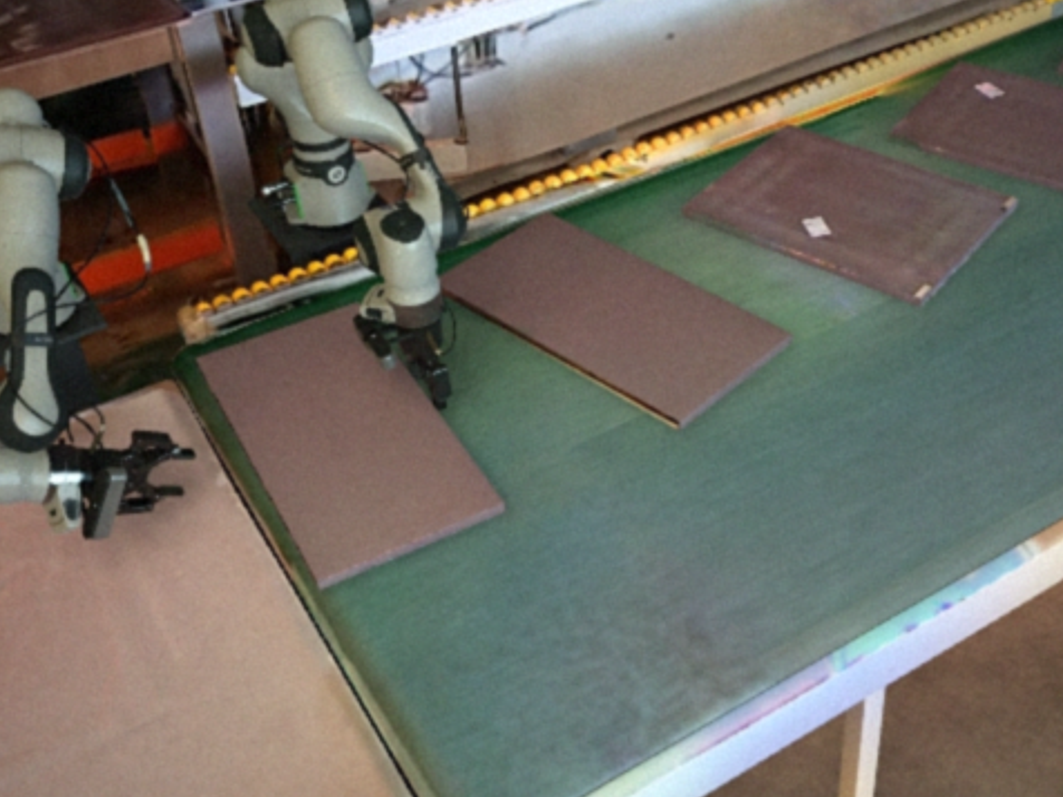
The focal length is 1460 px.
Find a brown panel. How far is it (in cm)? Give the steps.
Location: (367, 461)
Opposite edges: (261, 483), (424, 395)
Apparent size = sqrt((424 - 261)^2 + (483 - 395)^2) = 185 px
Actual size ≈ 30.7 cm
Distance = focal length * actual size / apparent size = 1460 * 30.7 / 185 = 242.3 cm
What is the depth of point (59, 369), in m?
2.776
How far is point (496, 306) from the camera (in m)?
2.645
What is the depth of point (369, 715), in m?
2.078
